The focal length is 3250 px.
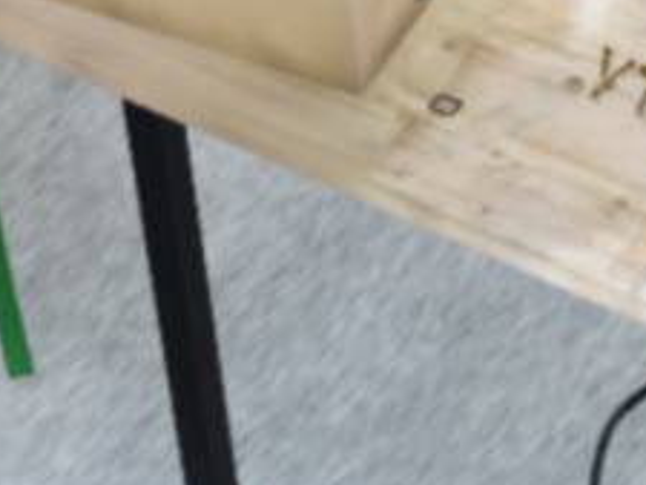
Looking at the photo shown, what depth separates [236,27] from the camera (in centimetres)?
191.3

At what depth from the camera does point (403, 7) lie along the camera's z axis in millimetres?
1917

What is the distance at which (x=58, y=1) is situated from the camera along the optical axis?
197.9 centimetres

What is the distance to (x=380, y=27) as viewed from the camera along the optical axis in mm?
1894
